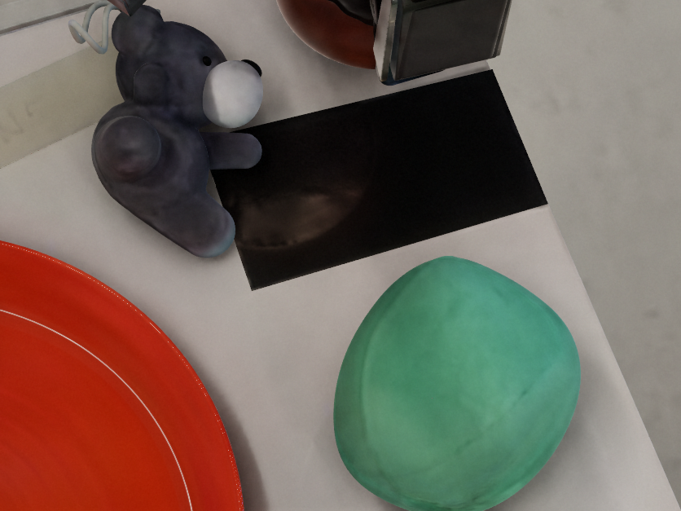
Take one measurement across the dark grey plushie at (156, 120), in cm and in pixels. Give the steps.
True size: about 5.4 cm
Opposite edges: (112, 197), (206, 35)
Apparent size = sqrt((206 - 112)^2 + (197 - 35)^2) = 187 px
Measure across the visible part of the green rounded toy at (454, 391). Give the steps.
True size: about 6.6 cm
Opposite edges: (398, 506), (511, 279)
Apparent size = sqrt((511 - 398)^2 + (506 - 279)^2) = 254 px
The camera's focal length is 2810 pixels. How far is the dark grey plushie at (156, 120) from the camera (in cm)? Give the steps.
Depth = focal length * true size / apparent size = 2810 * 5.4 / 187 = 81.1 cm
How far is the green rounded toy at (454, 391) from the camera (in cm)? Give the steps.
Depth = focal length * true size / apparent size = 2810 * 6.6 / 254 = 73.0 cm
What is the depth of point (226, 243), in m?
0.789
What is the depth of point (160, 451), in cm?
76.0
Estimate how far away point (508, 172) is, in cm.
81.3
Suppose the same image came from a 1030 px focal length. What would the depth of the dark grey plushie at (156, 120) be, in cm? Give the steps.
Depth = focal length * true size / apparent size = 1030 * 5.4 / 187 = 29.7 cm
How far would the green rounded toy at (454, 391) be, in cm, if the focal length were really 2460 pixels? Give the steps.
Depth = focal length * true size / apparent size = 2460 * 6.6 / 254 = 63.9 cm
